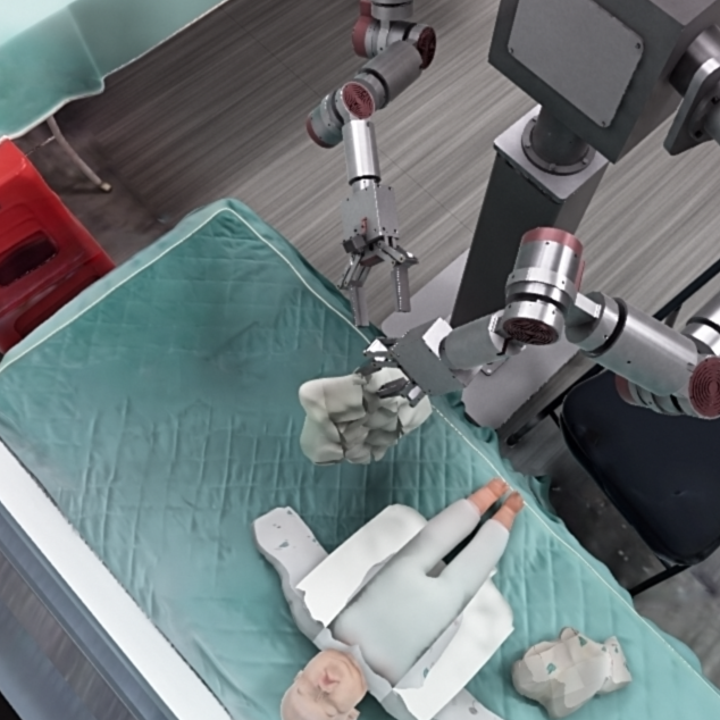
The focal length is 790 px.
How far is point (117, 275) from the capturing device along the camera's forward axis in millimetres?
1506

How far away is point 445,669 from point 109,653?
0.534 m

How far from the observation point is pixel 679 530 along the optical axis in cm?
155.6

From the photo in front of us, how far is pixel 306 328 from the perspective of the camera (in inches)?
57.55

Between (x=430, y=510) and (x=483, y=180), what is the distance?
1.342 meters

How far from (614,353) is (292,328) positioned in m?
0.755

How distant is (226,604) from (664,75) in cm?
101.8

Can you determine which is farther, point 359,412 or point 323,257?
point 323,257

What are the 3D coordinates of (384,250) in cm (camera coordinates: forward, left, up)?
(116.6, -3.8, 16.1)

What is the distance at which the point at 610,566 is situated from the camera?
193.0 centimetres

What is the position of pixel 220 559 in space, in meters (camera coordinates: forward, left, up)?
(1.293, 0.225, -0.325)

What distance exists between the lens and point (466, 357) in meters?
0.872

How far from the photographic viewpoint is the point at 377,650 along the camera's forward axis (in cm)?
115.1

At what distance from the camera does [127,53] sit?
1831 millimetres

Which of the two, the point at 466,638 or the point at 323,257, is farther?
the point at 323,257

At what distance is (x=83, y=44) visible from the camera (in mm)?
1731
